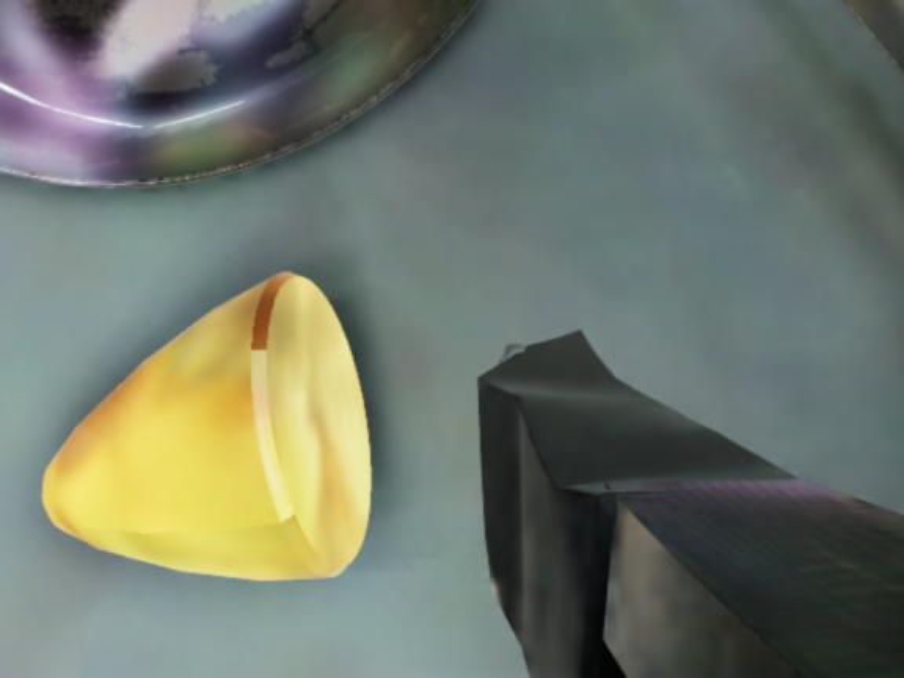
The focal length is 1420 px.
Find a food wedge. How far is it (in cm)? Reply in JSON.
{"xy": [275, 369], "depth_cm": 16.6}
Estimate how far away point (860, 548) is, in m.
0.065
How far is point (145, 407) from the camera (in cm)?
17.3
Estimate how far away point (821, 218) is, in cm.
19.3
